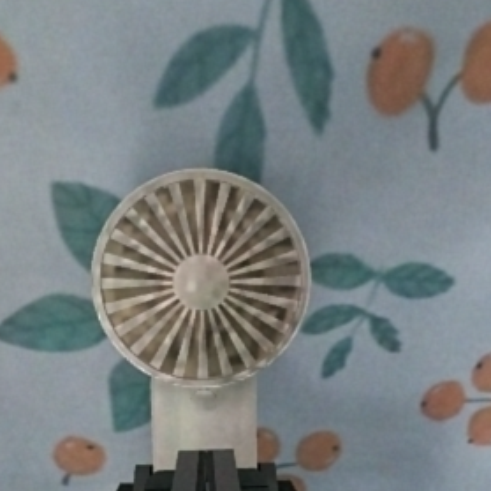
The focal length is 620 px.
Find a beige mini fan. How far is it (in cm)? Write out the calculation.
Position in the image: (199, 301)
Edges: (102, 324), (304, 314)
Apparent span = √((304 - 102)² + (324 - 314)²) = 202 px
True span ≈ 5.8 cm
Distance from the camera = focal length · true span / apparent span = 620 · 5.8 / 202 = 17.8 cm
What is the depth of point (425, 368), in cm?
25.4
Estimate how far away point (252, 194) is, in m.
0.17
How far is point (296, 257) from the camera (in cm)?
17.9
